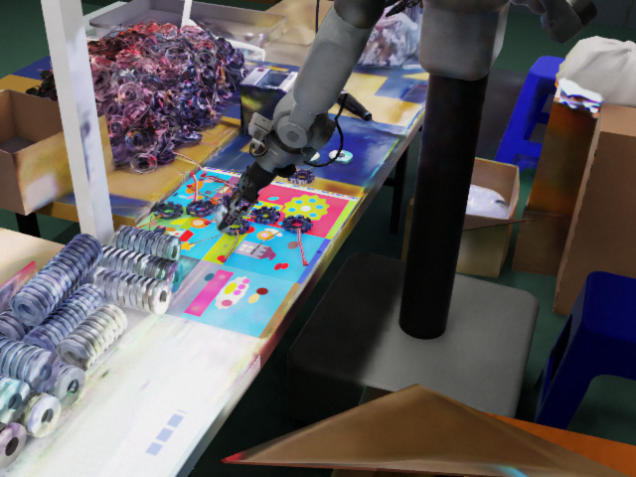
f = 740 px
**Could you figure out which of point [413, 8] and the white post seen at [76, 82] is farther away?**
That's point [413, 8].

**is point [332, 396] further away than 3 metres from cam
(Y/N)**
N

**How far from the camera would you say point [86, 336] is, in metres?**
1.17 metres, roughly.

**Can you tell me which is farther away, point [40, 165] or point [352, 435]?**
I think point [40, 165].

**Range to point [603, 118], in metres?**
2.19 metres from the camera.

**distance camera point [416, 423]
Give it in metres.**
Around 1.26 metres.

